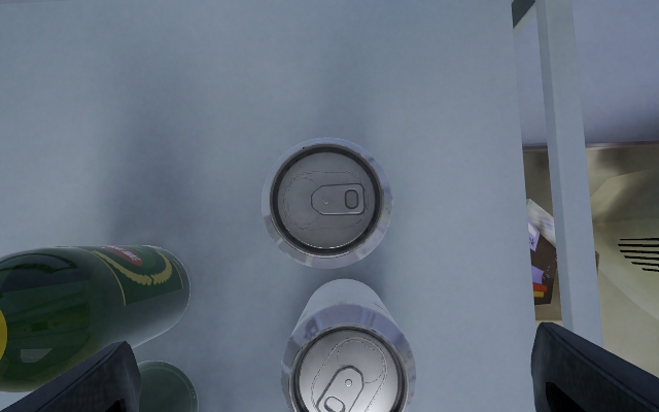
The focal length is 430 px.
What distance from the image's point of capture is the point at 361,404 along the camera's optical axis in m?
0.197

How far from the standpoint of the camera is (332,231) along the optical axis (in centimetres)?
20.4

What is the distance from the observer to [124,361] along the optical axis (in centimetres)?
9.3

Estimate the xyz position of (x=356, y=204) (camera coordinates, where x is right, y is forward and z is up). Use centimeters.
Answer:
(1.3, 20.4, 0.1)

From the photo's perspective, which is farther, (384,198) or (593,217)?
(593,217)

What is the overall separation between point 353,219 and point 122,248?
18.0cm

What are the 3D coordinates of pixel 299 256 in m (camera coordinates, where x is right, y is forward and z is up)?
(-0.015, 0.209, -0.025)

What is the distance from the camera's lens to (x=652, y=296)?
3.854 ft

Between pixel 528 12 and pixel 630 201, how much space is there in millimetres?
894

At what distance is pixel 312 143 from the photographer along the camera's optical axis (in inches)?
8.34

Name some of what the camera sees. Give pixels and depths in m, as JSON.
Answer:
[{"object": "white can", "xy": [330, 228], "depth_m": 0.204}, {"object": "rack", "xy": [577, 260], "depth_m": 0.325}]

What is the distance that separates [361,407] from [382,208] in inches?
3.61

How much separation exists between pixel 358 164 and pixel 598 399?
0.487 feet

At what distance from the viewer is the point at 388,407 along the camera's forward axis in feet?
0.647

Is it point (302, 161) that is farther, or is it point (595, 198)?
point (595, 198)

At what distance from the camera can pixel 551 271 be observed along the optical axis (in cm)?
124.6

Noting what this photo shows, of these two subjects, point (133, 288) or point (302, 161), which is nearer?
point (302, 161)

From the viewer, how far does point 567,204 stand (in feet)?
1.080
